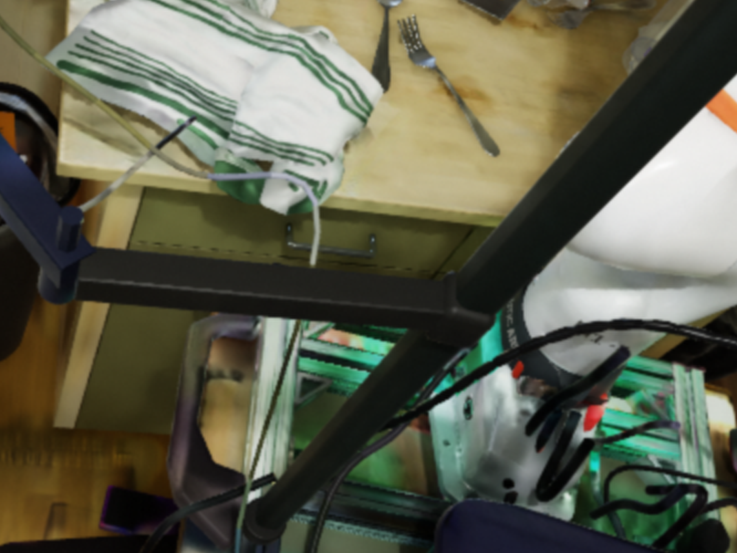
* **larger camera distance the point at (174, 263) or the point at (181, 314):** the point at (181, 314)
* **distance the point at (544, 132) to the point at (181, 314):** 0.52 meters
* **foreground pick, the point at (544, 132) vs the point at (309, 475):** the point at (309, 475)
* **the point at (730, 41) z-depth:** 0.41 meters
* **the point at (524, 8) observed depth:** 1.38 meters
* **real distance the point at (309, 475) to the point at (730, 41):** 0.50 meters
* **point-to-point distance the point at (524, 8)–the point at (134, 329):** 0.67 meters
